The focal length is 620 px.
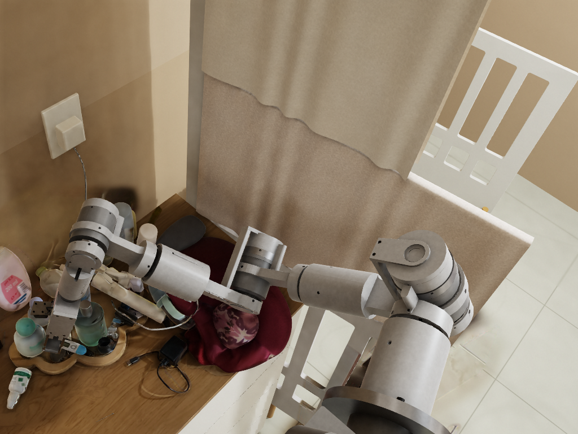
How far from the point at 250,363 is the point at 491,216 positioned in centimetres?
57.1

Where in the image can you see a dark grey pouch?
[185, 231]

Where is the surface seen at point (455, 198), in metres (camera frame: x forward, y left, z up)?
(1.082, -0.291, 0.033)

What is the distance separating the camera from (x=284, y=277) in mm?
1066

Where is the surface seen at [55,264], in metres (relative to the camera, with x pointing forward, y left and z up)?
(1.352, 0.510, -0.103)

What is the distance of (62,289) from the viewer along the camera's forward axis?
3.368ft

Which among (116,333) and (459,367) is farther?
(459,367)

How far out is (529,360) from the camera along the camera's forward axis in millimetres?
2551

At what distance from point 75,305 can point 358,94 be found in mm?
602

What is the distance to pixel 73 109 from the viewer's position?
3.740ft

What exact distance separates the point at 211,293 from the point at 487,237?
490 mm

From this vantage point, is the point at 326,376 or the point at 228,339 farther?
the point at 326,376

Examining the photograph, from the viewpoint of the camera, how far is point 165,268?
101.2 centimetres

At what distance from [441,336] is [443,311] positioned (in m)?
0.037

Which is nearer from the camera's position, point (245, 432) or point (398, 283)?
point (398, 283)

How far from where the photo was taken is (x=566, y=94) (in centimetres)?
222.8

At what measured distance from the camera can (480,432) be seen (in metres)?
2.331

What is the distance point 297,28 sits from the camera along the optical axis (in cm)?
100.5
